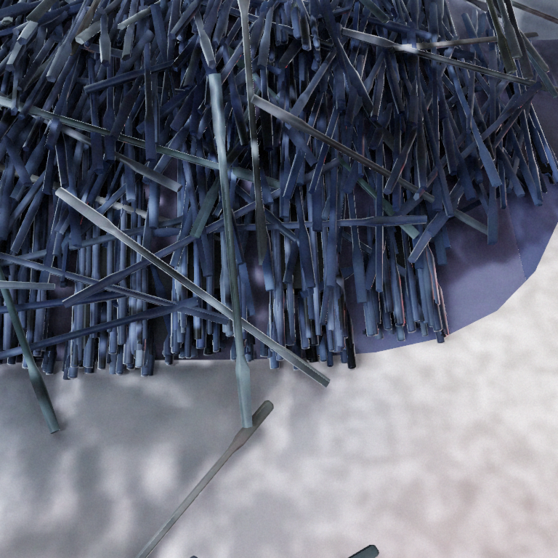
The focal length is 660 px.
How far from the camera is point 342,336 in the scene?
0.245m

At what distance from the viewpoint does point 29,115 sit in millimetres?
255

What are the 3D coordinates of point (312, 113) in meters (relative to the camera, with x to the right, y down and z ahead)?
(0.013, -0.066, 0.264)

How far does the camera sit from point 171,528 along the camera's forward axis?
20.6cm

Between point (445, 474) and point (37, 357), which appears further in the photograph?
point (37, 357)

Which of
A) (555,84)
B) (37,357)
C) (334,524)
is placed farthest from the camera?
(555,84)

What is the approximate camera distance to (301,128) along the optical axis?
242 mm

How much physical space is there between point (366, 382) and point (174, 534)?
0.085 metres

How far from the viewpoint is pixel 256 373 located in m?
0.243

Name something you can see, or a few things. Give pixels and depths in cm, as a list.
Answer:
- grey rod (266, 411): 23.0 cm

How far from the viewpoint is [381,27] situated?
11.56 inches

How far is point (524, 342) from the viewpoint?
0.828ft

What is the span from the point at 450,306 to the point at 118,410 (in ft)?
0.436

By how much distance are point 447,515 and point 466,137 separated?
160 mm

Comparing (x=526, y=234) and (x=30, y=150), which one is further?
(x=526, y=234)

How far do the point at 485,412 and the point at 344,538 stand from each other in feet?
0.225

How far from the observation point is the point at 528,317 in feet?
0.853

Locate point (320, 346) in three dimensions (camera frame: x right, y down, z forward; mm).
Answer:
(16, 25, 247)
